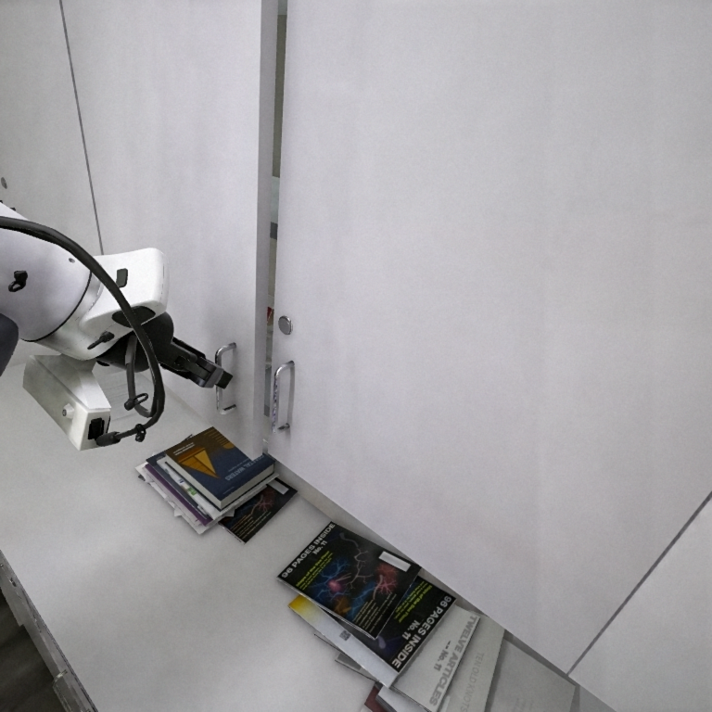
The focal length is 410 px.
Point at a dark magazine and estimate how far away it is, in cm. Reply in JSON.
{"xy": [381, 583], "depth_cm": 89.6}
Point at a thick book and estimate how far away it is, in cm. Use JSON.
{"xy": [208, 468], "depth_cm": 108.9}
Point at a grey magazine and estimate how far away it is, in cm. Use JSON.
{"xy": [467, 699], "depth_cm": 70.0}
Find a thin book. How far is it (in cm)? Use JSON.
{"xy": [180, 480], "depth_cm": 108.9}
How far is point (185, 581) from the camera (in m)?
0.905
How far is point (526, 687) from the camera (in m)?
0.750
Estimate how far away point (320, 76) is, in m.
0.366
